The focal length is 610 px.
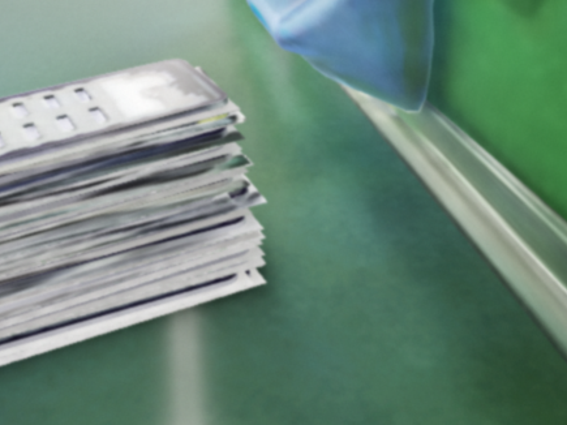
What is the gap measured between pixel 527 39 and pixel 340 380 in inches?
8.86

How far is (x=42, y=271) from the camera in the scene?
31.7 cm

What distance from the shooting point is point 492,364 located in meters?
0.31

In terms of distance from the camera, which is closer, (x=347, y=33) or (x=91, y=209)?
(x=91, y=209)

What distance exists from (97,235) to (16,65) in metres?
0.68

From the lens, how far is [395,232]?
432 mm

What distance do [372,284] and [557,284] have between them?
10.9 cm

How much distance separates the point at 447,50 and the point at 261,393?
312mm

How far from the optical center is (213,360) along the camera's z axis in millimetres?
327

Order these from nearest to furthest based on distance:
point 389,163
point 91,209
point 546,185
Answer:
point 91,209 < point 546,185 < point 389,163

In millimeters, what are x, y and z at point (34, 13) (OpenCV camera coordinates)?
(-493, -393, 1239)

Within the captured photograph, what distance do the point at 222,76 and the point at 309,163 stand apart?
29.9 cm

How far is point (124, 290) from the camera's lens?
35.2 cm

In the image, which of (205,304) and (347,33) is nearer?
(205,304)

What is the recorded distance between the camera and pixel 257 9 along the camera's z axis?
0.50 metres

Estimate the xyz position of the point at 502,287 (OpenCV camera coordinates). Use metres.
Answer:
(0.133, 0.046, 0.369)

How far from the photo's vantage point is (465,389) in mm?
298

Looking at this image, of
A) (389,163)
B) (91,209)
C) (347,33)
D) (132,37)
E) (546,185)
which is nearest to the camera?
(91,209)

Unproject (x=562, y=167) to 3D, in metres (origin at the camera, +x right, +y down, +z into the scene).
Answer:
(0.157, -0.025, 0.344)

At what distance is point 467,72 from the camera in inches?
17.74

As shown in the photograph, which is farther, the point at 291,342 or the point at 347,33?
the point at 347,33

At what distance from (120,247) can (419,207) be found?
231 millimetres

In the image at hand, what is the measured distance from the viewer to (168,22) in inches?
43.21
